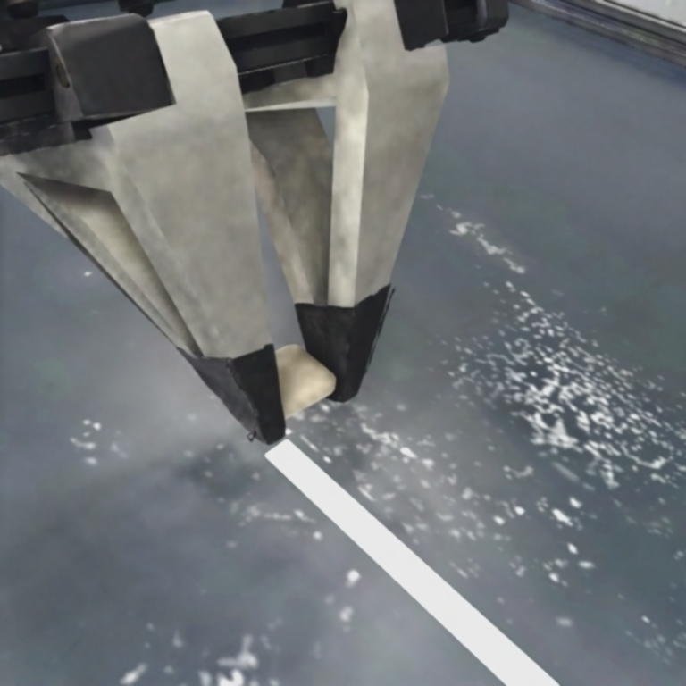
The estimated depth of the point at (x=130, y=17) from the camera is 4.7 inches.
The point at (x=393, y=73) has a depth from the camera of 6.1 inches.
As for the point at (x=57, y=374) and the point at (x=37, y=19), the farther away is the point at (x=57, y=374).
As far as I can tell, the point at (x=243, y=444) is 8.2 inches from the camera.
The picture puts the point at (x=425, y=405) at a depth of 8.9 inches.
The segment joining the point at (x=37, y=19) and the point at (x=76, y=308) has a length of 4.9 inches.
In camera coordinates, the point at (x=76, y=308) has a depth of 9.6 inches.
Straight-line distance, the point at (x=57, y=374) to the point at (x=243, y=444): 2.3 inches.
